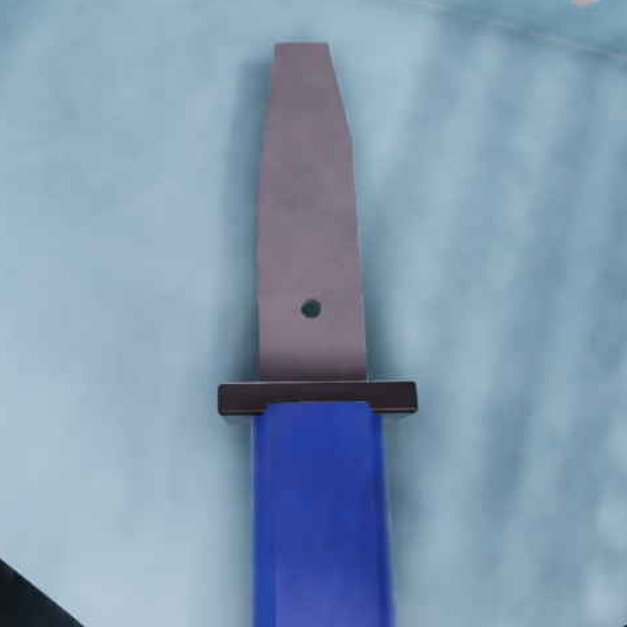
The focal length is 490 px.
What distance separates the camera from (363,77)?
13.1cm

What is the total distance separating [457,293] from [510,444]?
3.4 cm

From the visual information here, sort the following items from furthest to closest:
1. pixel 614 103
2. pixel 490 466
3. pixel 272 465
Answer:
pixel 614 103
pixel 490 466
pixel 272 465

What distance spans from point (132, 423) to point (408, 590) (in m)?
0.064

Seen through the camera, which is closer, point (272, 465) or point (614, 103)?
point (272, 465)

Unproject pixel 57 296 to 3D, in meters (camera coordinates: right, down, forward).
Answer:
(-0.057, -0.004, 0.105)

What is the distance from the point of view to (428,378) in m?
0.106

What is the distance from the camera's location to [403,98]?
0.130m

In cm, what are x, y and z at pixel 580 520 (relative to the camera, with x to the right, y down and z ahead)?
(5.3, 4.2, 10.0)

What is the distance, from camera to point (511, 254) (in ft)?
0.387

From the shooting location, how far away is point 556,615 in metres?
0.093

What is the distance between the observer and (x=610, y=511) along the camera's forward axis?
10.1 centimetres

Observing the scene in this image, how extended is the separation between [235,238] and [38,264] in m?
0.045

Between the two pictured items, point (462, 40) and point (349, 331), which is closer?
point (349, 331)

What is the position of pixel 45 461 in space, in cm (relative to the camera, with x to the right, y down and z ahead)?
(-5.5, 3.0, 9.3)

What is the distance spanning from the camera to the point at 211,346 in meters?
0.104

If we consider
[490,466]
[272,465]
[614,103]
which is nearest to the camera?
[272,465]

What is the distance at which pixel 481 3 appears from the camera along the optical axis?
0.137m

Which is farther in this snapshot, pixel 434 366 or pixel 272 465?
pixel 434 366

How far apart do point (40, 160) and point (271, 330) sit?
0.073 m

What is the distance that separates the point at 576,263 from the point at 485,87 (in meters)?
0.051

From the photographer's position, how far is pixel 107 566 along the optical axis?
0.288 feet

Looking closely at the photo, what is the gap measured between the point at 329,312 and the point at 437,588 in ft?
0.189
